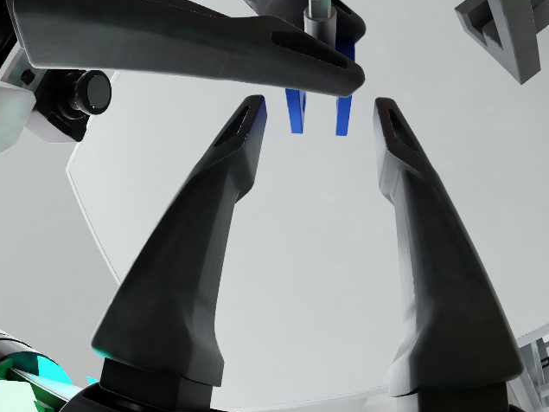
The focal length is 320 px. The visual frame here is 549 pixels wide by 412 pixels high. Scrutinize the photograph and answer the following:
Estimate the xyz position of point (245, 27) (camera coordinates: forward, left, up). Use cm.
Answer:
(5.5, 0.7, 3.4)

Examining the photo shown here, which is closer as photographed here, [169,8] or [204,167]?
[169,8]

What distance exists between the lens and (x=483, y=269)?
0.153ft

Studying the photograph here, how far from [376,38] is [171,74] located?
0.562 m

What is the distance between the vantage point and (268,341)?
33.58 inches

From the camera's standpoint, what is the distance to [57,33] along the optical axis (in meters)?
0.045

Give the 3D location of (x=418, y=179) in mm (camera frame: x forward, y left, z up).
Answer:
(63, -30, 5)

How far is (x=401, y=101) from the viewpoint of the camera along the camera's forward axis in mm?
521

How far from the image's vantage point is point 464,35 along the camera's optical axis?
1.407ft

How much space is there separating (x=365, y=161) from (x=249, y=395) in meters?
0.883

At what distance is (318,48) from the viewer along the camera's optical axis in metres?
0.066

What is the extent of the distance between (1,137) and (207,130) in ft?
2.310

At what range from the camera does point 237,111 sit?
0.086 meters

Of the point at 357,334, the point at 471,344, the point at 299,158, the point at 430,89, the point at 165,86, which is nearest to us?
the point at 471,344

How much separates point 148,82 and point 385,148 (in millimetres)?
916

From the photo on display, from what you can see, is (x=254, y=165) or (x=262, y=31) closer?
(x=262, y=31)

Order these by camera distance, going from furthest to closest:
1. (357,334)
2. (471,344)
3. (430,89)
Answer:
1. (357,334)
2. (430,89)
3. (471,344)

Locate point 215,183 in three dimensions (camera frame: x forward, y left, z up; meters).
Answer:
(0.070, 0.013, 0.005)

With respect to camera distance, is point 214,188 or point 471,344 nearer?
point 471,344

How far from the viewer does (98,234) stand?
119.1 cm

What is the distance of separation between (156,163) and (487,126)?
82.3cm

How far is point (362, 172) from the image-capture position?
0.595 meters
